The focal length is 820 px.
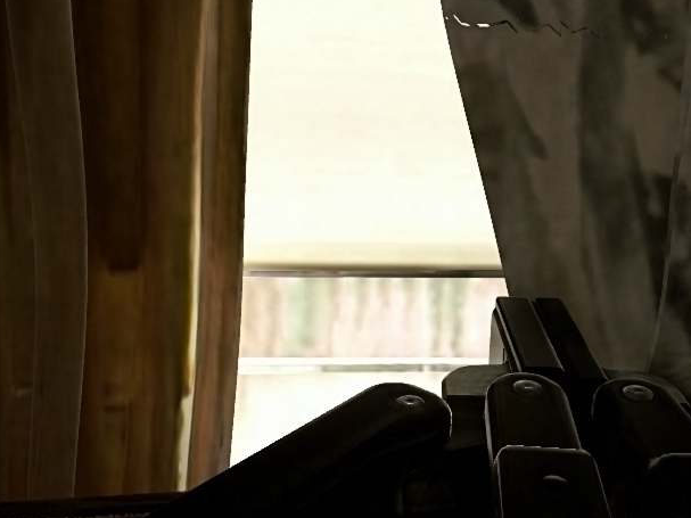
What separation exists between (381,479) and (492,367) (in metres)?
0.033

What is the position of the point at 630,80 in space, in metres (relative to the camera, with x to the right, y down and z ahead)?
(0.067, -0.042, 0.189)

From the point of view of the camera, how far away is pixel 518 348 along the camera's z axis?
13.9 centimetres

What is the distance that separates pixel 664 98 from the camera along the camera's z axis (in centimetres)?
18.8

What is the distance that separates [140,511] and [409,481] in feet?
0.242

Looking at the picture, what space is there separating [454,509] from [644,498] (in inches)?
1.11

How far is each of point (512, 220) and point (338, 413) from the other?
86 mm

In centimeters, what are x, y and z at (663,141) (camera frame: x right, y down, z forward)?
(7.4, -2.7, 18.8)

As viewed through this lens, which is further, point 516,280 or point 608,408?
point 516,280

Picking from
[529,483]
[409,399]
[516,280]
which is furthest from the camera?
[516,280]

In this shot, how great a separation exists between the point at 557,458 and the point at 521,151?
103mm

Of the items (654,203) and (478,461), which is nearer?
(478,461)

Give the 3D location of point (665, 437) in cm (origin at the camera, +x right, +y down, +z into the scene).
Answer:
(4.4, 2.4, 11.0)

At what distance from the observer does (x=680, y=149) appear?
0.444ft

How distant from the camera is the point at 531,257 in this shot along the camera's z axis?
0.186 metres

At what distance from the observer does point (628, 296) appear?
0.614ft

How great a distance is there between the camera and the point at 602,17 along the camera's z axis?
0.190m

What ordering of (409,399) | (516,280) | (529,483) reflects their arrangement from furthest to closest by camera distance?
(516,280) > (409,399) > (529,483)

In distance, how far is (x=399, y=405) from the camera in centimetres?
11.7

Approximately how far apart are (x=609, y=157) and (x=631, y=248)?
0.022 meters

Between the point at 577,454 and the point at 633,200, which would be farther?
the point at 633,200

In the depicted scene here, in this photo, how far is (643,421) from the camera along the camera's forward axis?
0.114 metres

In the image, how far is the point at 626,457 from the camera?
0.361 ft
